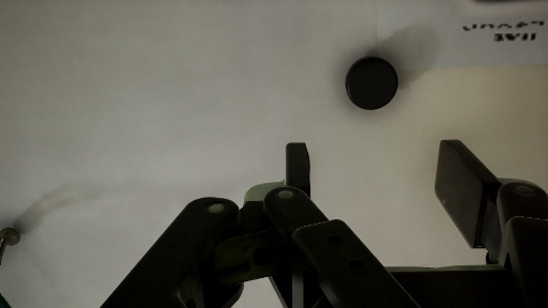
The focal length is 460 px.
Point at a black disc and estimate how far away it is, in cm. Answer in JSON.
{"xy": [368, 76], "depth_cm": 18.7}
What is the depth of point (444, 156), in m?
0.160
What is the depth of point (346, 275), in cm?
8.5
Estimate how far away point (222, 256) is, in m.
0.116
